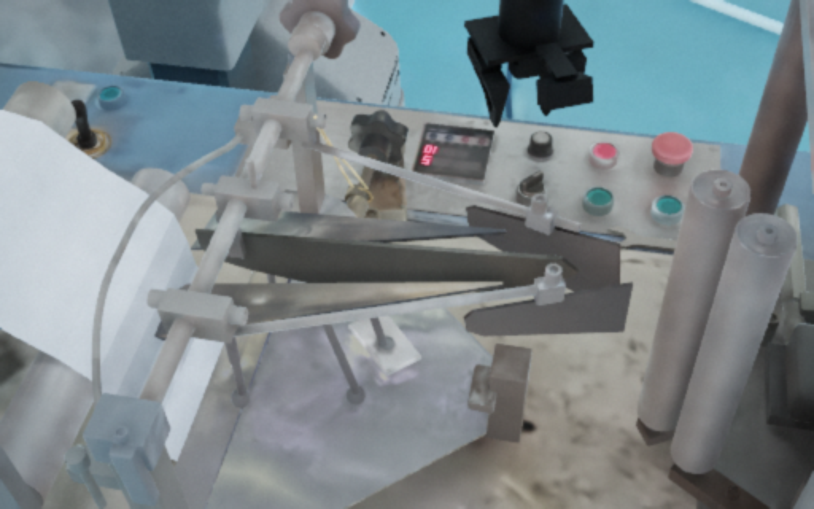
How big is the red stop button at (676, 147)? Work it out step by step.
True span ~ 3.9 cm
Edge pixels: (651, 147), (692, 147)
Span in pixels = 692 - 651 = 41 px
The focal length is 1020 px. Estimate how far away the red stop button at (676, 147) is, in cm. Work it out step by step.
Depth = focal length * true span / span in pixels = 1020 * 3.9 / 41 = 97.0 cm
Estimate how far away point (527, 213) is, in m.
0.655
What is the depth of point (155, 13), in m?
1.391
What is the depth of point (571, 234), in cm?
65.5
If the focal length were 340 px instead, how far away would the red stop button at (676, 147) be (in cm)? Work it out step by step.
Depth = focal length * true span / span in pixels = 340 * 3.9 / 41 = 32.3 cm
